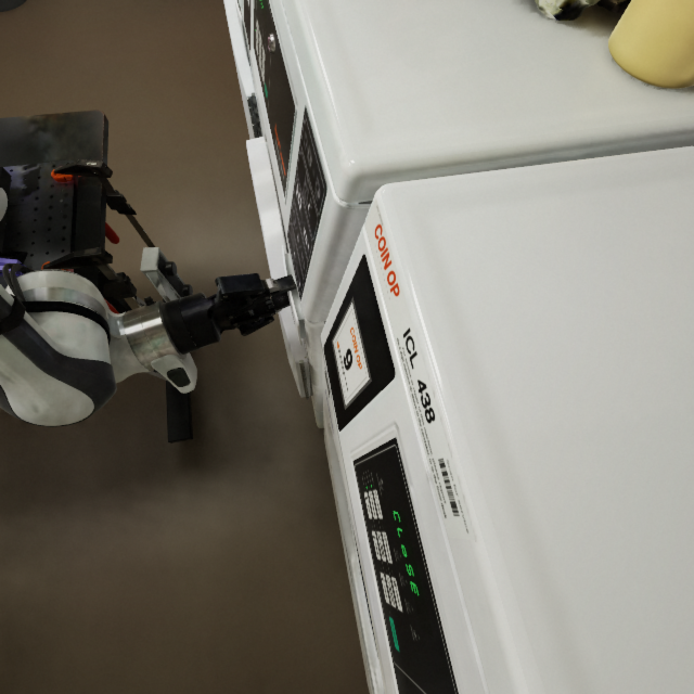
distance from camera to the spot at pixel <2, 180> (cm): 67.0
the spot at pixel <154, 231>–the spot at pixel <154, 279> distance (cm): 129.6
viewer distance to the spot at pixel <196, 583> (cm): 115.5
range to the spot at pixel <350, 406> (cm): 39.0
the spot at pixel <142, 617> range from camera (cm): 111.7
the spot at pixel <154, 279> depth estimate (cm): 51.3
